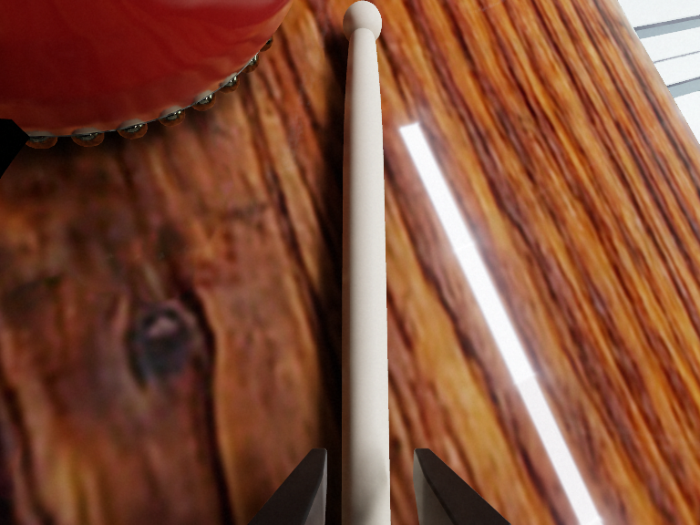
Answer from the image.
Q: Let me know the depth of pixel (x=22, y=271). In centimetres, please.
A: 11.6 centimetres.
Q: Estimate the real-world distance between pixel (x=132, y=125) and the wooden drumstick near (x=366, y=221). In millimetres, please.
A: 78 millimetres.
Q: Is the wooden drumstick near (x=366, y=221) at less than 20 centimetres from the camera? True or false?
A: True.
